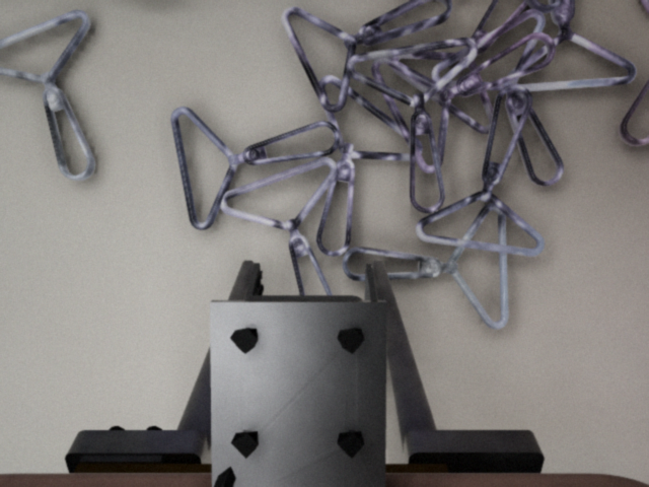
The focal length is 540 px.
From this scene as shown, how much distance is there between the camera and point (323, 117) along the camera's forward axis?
0.704ft

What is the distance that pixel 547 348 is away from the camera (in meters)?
0.211

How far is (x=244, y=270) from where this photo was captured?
185 mm

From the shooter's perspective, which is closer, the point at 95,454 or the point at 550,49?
the point at 95,454

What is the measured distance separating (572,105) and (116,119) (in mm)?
181

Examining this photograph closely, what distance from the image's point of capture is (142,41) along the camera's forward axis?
0.710 feet

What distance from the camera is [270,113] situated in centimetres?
21.5

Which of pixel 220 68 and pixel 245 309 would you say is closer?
pixel 245 309

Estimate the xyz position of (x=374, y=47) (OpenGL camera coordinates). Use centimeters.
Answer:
(2.0, 7.8, -21.5)

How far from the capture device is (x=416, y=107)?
201 millimetres

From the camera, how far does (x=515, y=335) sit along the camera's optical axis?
212 millimetres

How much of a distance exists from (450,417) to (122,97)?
18.1 centimetres

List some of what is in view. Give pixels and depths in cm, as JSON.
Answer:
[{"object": "metal hook", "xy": [298, 248], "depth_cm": 20.8}]

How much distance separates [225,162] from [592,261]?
0.149m

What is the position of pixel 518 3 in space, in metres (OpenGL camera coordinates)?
(0.077, 0.095, -0.214)

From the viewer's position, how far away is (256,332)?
0.082 metres

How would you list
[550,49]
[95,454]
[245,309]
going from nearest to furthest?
[245,309]
[95,454]
[550,49]

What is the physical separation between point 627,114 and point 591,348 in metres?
0.091
